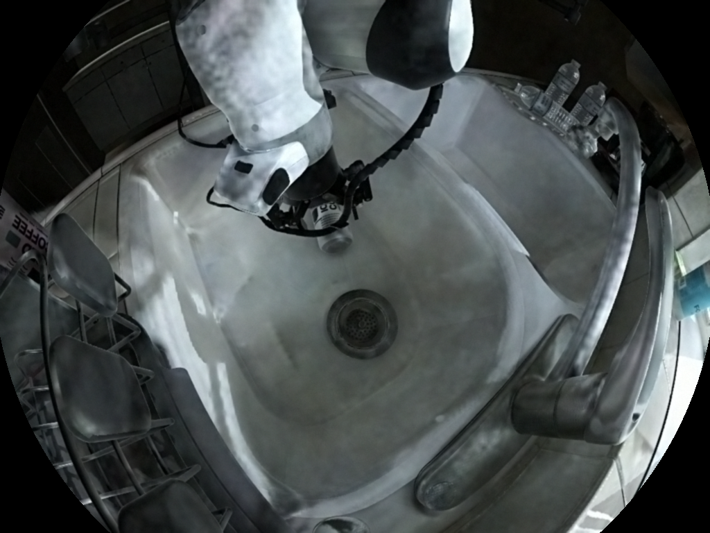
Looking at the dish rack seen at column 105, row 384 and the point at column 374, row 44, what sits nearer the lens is the dish rack seen at column 105, row 384.
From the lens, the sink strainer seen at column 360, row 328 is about 16.0 in away.
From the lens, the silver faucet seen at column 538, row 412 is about 4.9 in away.
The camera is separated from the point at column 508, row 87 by 18.9 in.
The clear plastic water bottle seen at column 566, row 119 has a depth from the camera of 15.3 in.
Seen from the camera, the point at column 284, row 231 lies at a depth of 14.0 in.
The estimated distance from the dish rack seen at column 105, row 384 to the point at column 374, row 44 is 8.8 in.
